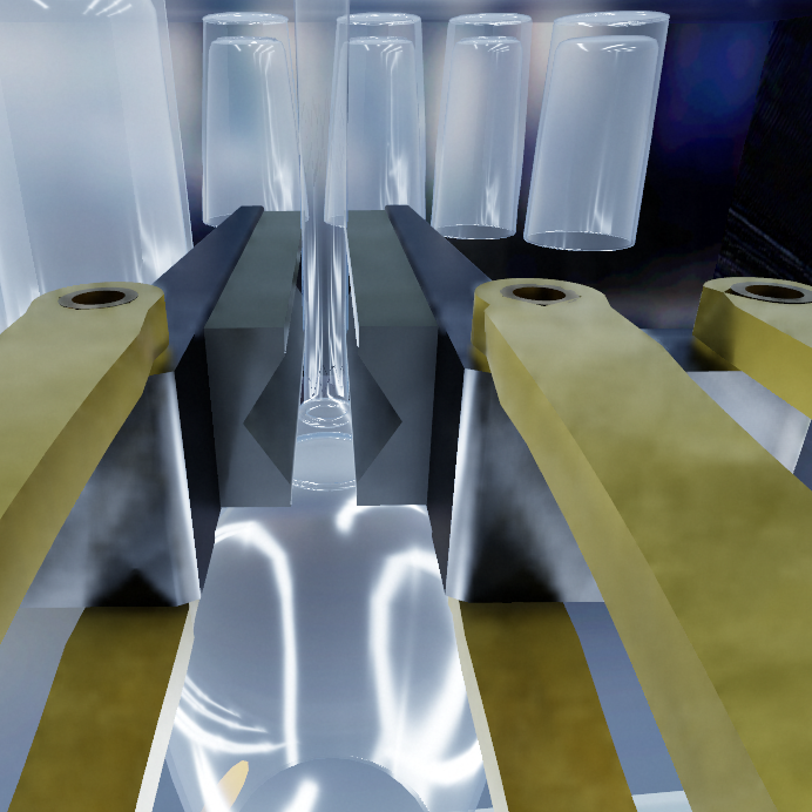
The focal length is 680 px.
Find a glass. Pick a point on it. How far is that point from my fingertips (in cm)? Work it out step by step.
Where the fingertips would meet: at (325, 267), depth: about 12.6 cm
Glass: at (586, 142), depth: about 46.3 cm
Forward = object depth - fingertip depth = 46.3 - 12.6 = 33.7 cm
Right of the fingertips: about 17.5 cm
Down from the fingertips: about -16.2 cm
Straight-line distance = sqrt(forward^2 + right^2 + down^2) = sqrt(33.7^2 + 17.5^2 + (-16.2)^2) = 41.3 cm
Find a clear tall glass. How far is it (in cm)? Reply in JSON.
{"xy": [36, 153], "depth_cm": 17.6}
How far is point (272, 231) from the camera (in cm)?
10.6
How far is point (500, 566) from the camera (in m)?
0.059
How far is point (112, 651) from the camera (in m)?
0.056
